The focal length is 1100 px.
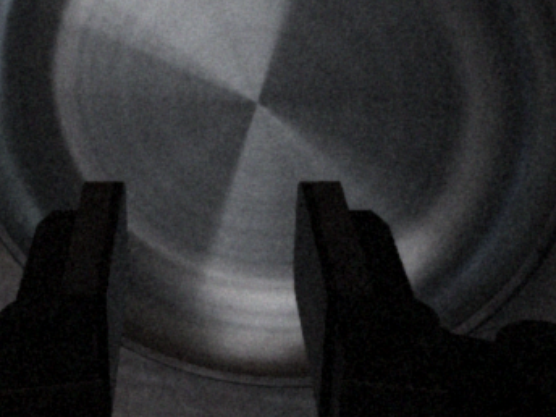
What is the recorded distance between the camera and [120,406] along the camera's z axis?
0.990 feet

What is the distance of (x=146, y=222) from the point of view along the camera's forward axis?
0.878 feet

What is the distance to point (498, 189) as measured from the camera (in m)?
0.244

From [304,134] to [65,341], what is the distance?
0.120 meters

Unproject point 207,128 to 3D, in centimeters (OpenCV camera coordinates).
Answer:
(-1.6, -1.9, 25.3)

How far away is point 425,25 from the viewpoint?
0.232 metres

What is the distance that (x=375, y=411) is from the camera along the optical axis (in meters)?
0.123

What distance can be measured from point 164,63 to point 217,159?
0.086ft

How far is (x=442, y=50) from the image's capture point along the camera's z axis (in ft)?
0.769

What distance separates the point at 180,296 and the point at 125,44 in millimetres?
66

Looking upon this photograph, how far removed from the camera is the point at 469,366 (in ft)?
0.483

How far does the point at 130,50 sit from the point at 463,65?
0.240 feet

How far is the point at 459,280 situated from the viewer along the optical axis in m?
0.253

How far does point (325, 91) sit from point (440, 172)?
0.032 meters

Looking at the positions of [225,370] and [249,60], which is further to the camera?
[225,370]

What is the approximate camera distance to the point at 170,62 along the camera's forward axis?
0.246 metres

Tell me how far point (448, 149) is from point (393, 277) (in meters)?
0.086

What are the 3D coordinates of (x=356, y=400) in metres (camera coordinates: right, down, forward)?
(0.009, 0.021, 0.124)

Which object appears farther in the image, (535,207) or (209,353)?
(209,353)

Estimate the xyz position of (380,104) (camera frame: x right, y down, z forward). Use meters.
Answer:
(0.022, -0.023, 0.243)
